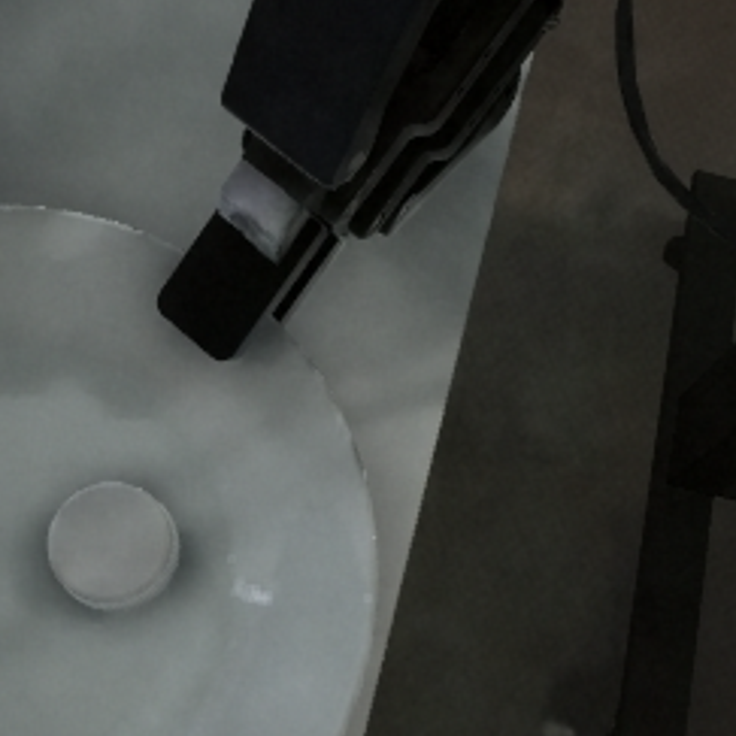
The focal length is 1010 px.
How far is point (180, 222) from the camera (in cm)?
27.2
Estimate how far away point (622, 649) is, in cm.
103.1
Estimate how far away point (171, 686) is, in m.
0.23
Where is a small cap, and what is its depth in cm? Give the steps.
Location: (113, 519)
Edge pixels: (67, 500), (160, 593)
Size in pixels = √((160 - 67)² + (593 - 500)²) = 132 px
Physical size ≈ 2.9 cm
Depth = focal length × physical size / size in pixels = 1010 × 2.9 / 132 = 22.2 cm
